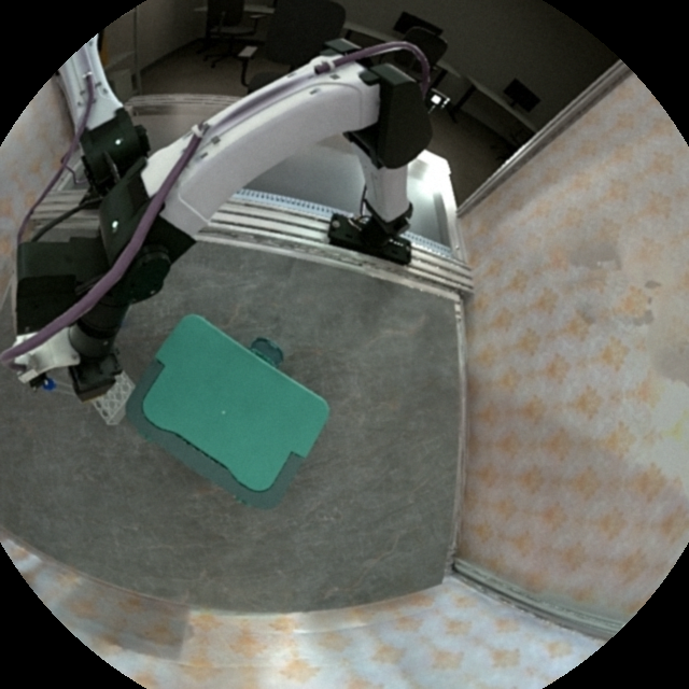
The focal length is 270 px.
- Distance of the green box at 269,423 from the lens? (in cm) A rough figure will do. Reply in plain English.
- The camera is 28 cm from the green box at 269,423.
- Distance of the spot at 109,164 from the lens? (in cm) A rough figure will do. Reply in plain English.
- The camera is 17 cm from the spot at 109,164.
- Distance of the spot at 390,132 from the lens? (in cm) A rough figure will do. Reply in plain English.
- The camera is 18 cm from the spot at 390,132.
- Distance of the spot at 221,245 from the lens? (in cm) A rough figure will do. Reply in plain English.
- The camera is 47 cm from the spot at 221,245.
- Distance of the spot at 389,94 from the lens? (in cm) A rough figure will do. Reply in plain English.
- The camera is 13 cm from the spot at 389,94.
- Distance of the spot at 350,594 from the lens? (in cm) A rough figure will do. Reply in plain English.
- The camera is 37 cm from the spot at 350,594.
